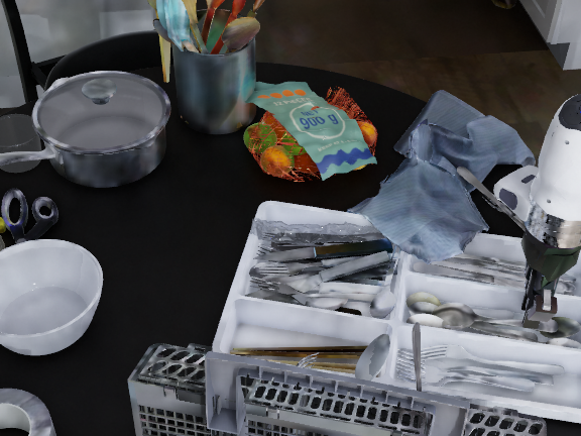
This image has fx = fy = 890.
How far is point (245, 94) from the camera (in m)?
1.45
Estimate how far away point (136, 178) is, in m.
1.37
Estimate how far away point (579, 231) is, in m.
1.04
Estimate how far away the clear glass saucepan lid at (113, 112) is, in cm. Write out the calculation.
Actual span ≈ 20.2 cm
Edge pixels: (33, 112), (170, 112)
Span in pixels = 170 - 33 = 137 px
Distance = focal length * actual span / span in pixels = 890 * 20.2 / 137 = 131.2 cm
